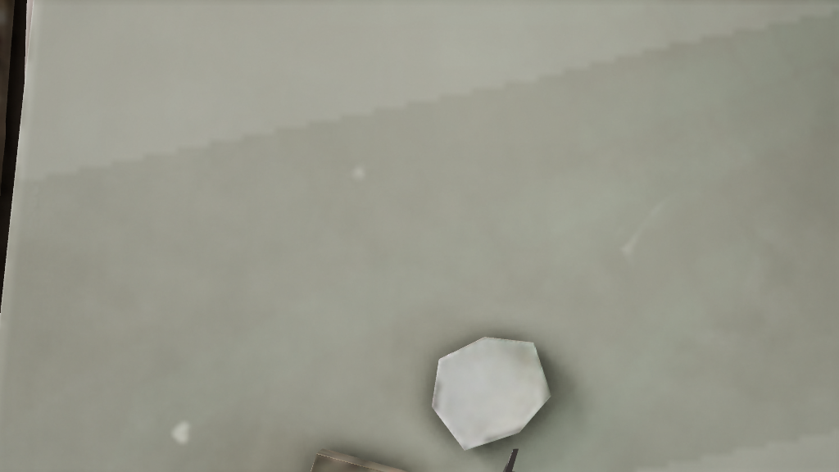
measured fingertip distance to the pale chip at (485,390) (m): 0.038
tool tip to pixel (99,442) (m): 0.084
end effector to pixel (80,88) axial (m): 0.087
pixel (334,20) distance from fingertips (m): 0.110
